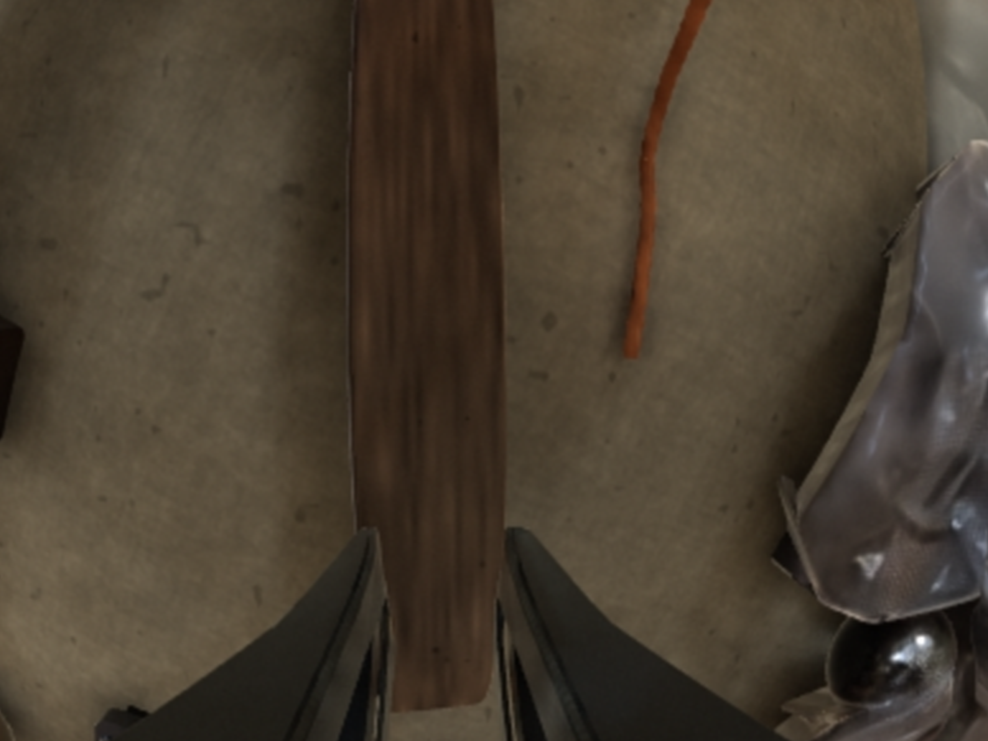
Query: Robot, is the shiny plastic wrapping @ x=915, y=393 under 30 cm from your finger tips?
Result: yes
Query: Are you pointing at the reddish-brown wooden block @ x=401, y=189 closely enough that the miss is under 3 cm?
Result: no
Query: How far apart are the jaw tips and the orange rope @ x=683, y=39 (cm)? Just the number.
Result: 14.5
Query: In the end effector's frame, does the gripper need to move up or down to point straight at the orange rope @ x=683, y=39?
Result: up
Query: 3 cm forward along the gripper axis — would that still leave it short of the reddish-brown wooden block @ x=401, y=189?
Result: yes
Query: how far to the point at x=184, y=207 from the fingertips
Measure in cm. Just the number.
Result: 14.9
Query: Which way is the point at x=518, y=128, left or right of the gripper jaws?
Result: right
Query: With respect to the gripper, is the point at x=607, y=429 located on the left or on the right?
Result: right
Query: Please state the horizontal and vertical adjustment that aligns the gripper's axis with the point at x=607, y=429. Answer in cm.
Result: right by 6.0 and down by 3.7
